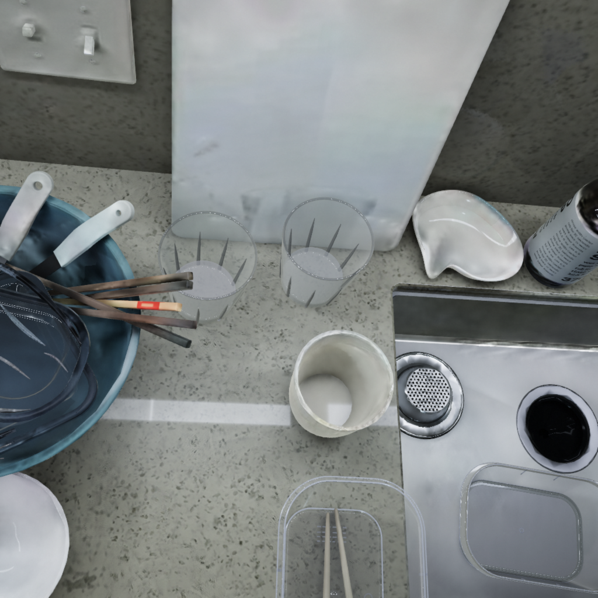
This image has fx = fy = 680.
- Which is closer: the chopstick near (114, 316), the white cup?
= chopstick
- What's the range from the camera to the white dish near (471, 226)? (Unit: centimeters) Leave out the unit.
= 80
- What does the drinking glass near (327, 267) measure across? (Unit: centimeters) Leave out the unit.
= 11
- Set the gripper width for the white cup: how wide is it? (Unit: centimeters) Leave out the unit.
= 10
